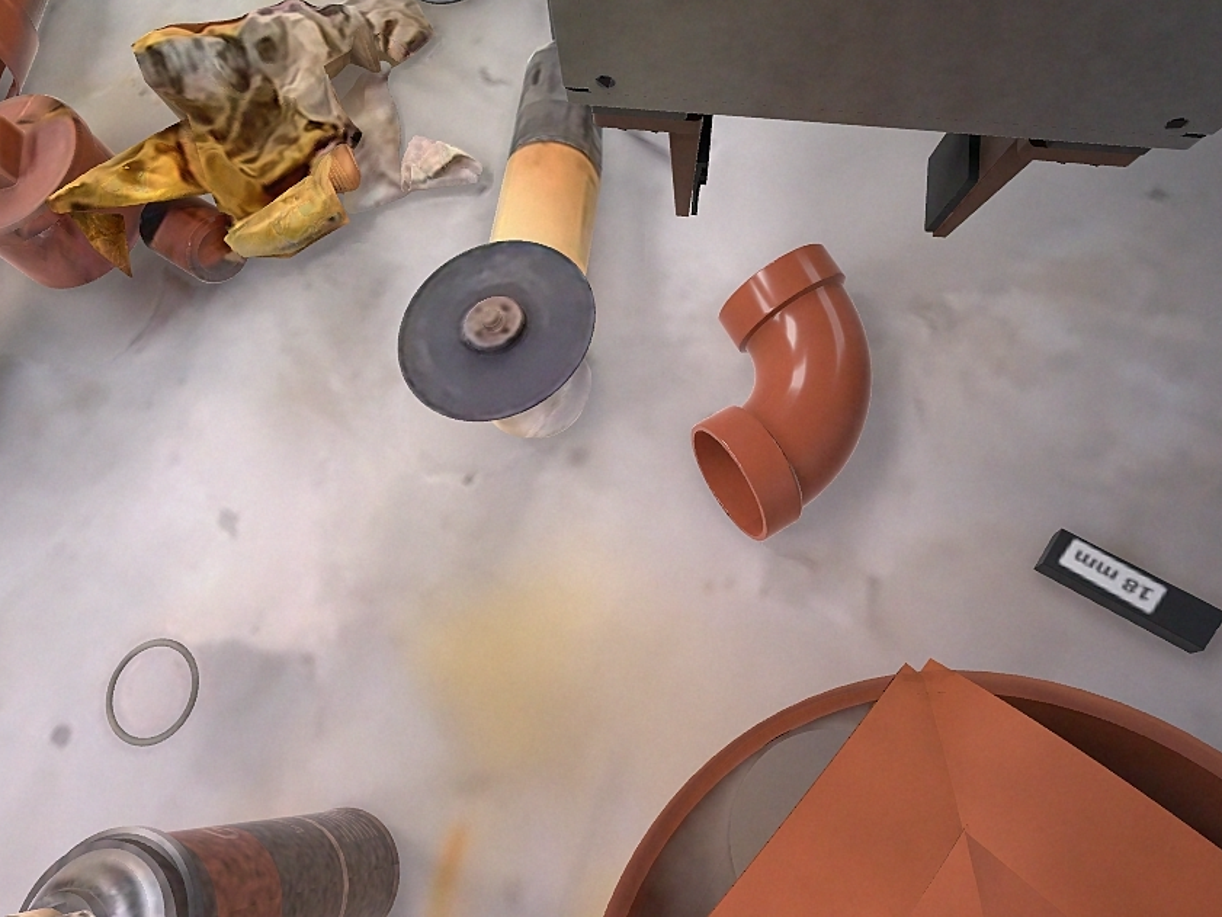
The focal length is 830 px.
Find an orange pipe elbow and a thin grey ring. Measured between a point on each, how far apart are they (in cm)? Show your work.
Orange pipe elbow: pixel (823, 346), depth ≈ 41.6 cm
Thin grey ring: pixel (179, 645), depth ≈ 49.5 cm
Difference across the image ≈ 40.2 cm
Depth difference = 49.5 - 41.6 = 7.9 cm
Straight-line distance = √(difference across the image² + depth difference²) = √(40.2² + 7.9²) = 41.0 cm
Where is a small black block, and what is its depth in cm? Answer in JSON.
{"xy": [1118, 584], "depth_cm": 39.1}
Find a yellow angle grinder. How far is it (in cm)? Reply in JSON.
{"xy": [484, 303], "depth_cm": 41.7}
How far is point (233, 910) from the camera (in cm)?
30.0
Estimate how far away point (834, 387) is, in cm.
41.0
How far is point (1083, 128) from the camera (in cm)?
18.3
